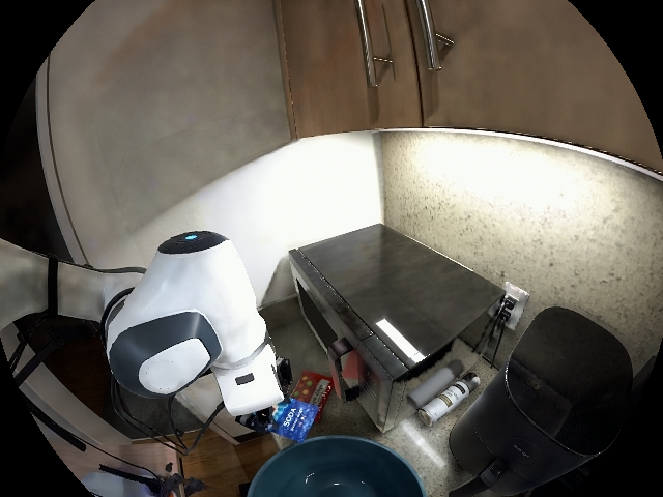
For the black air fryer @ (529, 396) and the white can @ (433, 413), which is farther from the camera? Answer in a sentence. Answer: That would be the white can.
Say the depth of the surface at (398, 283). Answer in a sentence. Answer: The depth is 482 mm.
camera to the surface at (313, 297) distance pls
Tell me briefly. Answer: Roughly 531 mm from the viewpoint.
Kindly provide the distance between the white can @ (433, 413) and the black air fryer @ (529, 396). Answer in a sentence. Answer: They're about 270 mm apart.
